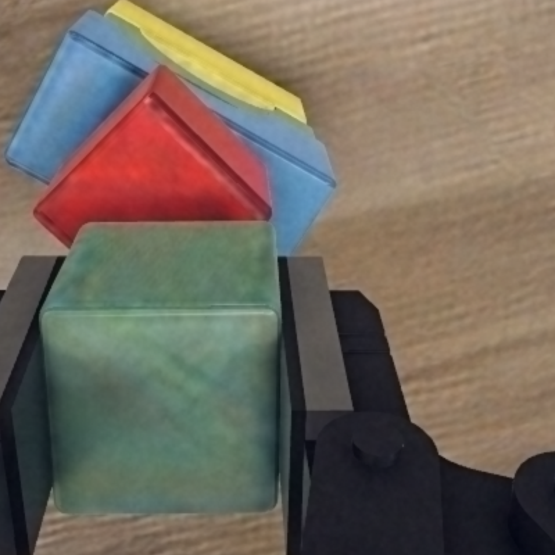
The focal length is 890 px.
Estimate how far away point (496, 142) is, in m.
0.27
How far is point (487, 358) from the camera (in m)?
0.29
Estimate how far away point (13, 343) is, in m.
0.11
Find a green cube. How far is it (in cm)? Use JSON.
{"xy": [185, 394], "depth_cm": 11.0}
